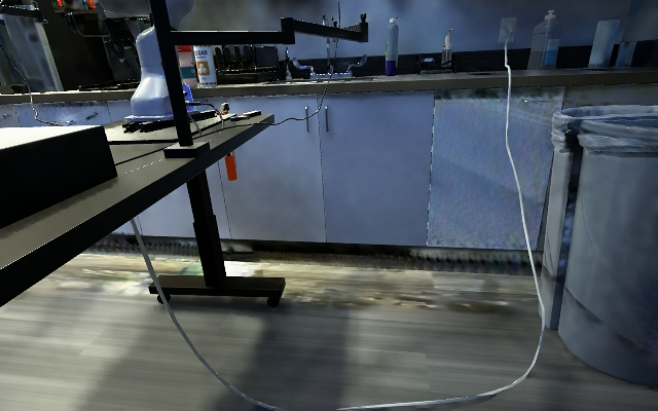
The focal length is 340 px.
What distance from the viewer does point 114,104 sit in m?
1.567

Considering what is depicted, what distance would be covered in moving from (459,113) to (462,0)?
0.779 m

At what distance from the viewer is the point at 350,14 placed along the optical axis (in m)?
1.830

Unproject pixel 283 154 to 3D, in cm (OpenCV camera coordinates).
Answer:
(-20.3, -22.6, 153.2)

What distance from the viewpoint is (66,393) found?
1.091 m

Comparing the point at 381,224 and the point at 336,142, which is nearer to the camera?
the point at 336,142

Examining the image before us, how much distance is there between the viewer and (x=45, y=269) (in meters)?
0.354

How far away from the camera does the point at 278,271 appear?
5.529 ft

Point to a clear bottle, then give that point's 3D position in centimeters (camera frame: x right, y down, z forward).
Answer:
[541,36], at (100.7, -80.2, 163.3)

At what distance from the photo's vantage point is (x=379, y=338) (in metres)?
1.251

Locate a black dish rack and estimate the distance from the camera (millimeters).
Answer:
(261, 55), 1662 millimeters

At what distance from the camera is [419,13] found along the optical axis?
178.0 cm

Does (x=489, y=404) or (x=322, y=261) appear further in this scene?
(x=322, y=261)

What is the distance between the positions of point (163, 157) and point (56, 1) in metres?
1.387

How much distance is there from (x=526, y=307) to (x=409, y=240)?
52.9cm

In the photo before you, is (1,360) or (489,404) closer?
(489,404)

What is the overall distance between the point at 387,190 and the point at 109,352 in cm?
123.7

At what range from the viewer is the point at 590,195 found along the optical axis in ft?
3.228

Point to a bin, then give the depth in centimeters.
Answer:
(567, 131), 101.5 centimeters

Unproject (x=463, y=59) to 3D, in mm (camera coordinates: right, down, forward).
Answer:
(705, -770, 1810)
